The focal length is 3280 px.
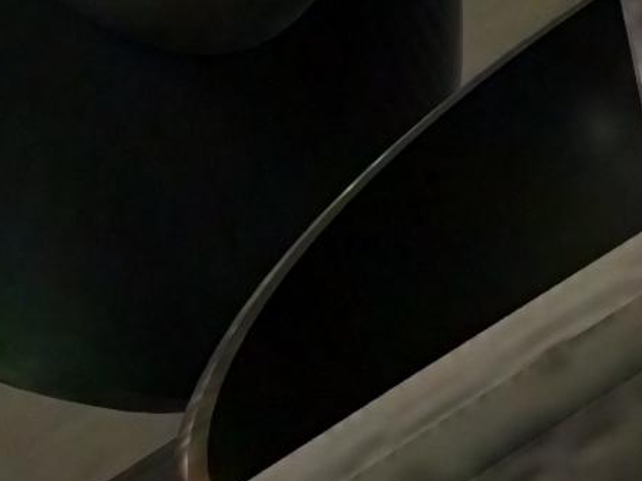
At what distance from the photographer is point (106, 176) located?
3.114ft

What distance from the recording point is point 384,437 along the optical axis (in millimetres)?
339

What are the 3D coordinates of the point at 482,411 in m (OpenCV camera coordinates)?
(0.016, 0.017, 0.335)

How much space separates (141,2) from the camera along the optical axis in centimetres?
96.4

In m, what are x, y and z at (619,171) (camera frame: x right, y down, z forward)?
(0.062, -0.014, 0.679)

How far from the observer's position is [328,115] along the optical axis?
1068 millimetres

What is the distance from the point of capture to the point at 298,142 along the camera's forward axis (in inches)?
41.20

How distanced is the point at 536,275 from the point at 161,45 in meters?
0.333

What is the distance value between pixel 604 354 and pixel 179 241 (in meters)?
0.643

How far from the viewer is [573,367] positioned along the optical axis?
334 millimetres

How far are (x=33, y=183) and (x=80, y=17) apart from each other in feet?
0.205

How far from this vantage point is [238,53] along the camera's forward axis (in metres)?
1.026

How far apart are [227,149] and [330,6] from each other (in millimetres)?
99

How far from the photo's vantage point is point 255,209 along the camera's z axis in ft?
3.326

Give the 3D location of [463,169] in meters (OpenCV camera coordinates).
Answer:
(0.029, -0.014, 0.663)

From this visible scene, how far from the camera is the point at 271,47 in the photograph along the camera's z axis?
104.5cm
